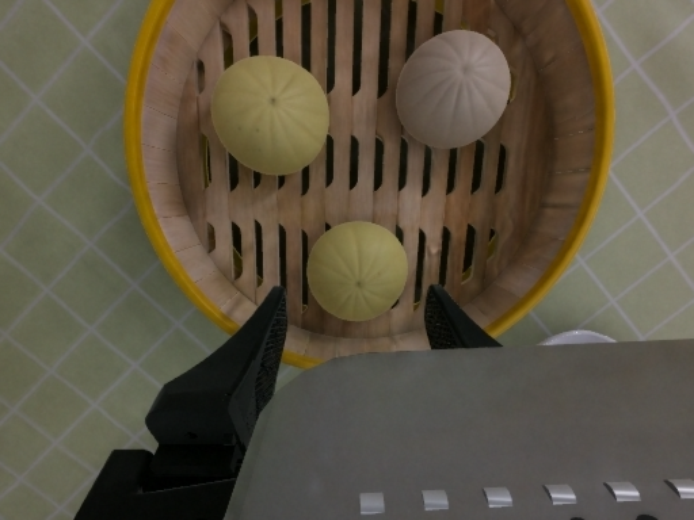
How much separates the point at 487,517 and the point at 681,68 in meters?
0.290

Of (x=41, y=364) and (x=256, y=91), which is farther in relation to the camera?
(x=41, y=364)

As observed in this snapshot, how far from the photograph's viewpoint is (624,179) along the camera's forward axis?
205 mm

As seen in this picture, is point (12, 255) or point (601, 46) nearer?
point (601, 46)

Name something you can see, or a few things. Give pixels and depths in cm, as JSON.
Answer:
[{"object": "yellow steamed bun", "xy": [358, 270], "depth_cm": 15.2}]

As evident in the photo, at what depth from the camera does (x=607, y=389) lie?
2.3 centimetres

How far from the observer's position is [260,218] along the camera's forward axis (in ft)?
0.597

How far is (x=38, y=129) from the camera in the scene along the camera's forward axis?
196mm

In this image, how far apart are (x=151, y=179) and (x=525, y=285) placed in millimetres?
197

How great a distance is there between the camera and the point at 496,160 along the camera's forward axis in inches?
6.93

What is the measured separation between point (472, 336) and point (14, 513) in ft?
1.273

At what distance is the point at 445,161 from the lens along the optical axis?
0.577ft

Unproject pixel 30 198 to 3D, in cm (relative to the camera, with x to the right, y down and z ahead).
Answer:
(-20.5, -4.0, 20.3)

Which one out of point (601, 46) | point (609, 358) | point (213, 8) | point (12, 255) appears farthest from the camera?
point (12, 255)

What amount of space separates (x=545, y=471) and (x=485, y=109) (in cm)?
15.5

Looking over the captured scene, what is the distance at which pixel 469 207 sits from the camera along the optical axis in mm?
181

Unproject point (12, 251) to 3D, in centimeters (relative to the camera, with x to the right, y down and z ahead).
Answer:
(-22.6, -0.6, 21.2)

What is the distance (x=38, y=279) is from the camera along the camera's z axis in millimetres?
216
